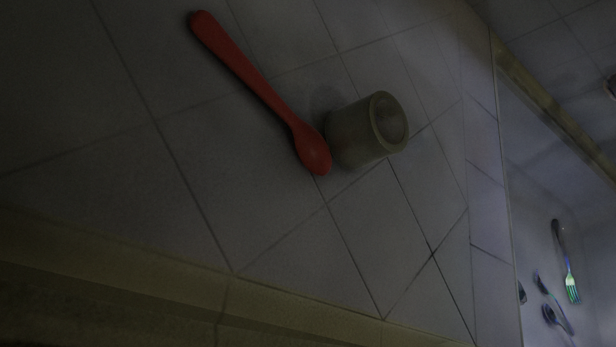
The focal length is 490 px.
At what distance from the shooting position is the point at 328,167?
39.7 cm

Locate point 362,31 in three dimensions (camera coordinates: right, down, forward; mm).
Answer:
(57, -146, 499)

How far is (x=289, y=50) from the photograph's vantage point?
41.0 centimetres

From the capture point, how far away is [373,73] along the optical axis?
492 mm

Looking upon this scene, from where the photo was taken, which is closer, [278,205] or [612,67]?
[278,205]

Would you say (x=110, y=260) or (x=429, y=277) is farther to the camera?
(x=429, y=277)

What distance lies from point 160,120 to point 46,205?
8.5 cm

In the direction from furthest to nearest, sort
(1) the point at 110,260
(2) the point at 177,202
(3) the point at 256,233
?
(3) the point at 256,233 → (2) the point at 177,202 → (1) the point at 110,260

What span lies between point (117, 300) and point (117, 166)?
0.073m

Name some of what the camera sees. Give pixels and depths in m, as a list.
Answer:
- spoon (302,131): 0.378 m
- utensil (569,282): 1.192 m

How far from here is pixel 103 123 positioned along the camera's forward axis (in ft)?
0.911

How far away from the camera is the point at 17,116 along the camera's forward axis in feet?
0.811

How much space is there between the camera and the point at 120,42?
29.9 cm

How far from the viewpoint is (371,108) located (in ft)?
1.262

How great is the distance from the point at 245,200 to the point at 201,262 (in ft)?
0.180

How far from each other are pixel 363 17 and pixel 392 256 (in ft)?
0.818

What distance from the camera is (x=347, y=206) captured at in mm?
410

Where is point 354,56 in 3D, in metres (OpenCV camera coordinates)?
(0.046, -0.115, 0.476)
